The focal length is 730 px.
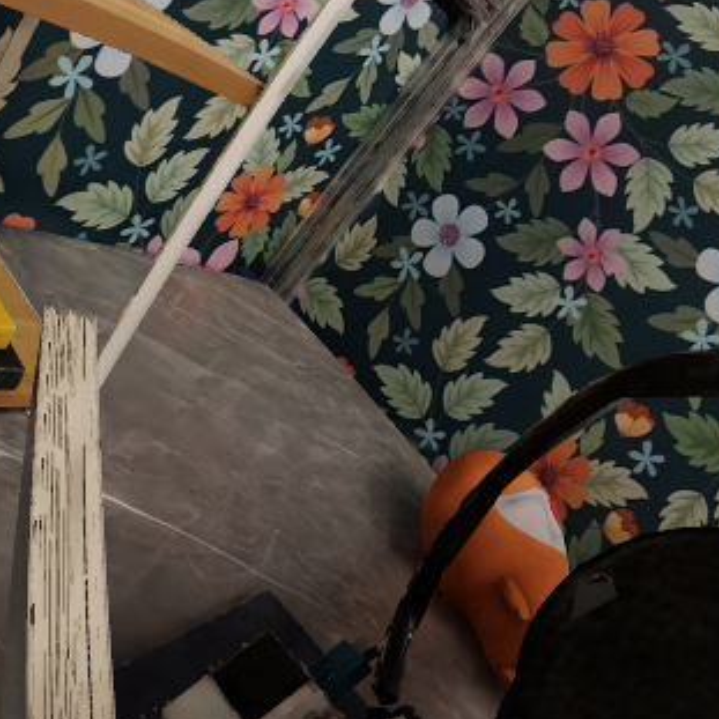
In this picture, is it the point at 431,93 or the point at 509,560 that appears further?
the point at 431,93

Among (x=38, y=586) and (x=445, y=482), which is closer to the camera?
(x=38, y=586)

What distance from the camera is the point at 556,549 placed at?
492 mm

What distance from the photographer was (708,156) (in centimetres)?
64.0

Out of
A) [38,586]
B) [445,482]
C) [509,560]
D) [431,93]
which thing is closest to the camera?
[38,586]

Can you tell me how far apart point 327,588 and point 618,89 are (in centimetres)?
56.7

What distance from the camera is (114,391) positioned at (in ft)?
1.424

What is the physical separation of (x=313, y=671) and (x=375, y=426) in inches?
18.15

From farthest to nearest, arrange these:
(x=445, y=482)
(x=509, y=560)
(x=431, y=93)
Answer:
(x=431, y=93), (x=445, y=482), (x=509, y=560)

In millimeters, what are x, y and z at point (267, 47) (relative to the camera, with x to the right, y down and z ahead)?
(-73, -283, 620)

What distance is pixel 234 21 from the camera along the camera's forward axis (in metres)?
0.578

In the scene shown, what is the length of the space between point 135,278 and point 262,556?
0.291 meters

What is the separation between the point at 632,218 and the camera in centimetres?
67.8

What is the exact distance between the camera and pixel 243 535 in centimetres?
40.8

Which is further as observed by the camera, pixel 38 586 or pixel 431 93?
pixel 431 93

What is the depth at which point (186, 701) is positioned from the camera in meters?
0.208

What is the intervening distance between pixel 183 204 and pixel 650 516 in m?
0.534

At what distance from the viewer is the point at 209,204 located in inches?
12.10

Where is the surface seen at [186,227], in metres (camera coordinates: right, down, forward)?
(-0.073, -0.058, 0.308)

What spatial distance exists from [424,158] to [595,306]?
0.814ft

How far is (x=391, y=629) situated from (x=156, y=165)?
521 millimetres

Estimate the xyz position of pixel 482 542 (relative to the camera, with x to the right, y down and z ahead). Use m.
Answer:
(0.084, 0.120, 0.479)

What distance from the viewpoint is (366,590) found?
1.474ft
